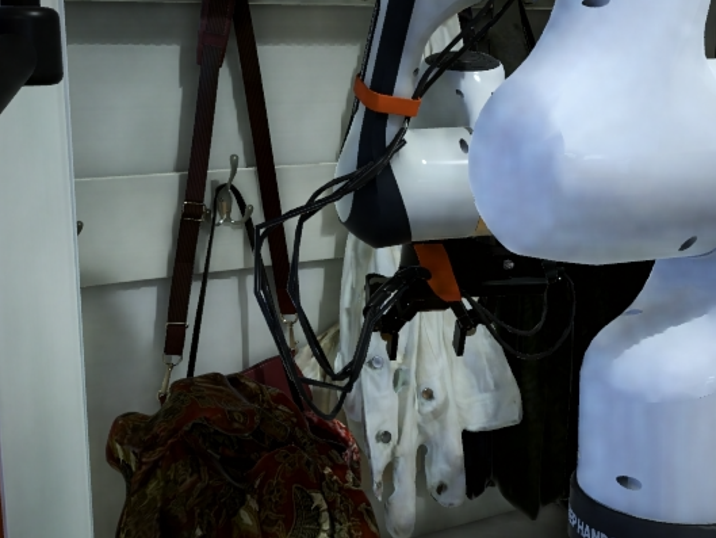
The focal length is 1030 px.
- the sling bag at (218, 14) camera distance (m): 1.31
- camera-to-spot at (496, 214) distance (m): 0.53
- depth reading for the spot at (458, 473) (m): 1.46
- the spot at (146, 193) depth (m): 1.34
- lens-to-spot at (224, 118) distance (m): 1.39
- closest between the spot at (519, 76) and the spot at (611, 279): spot at (519, 76)
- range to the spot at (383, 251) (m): 1.37
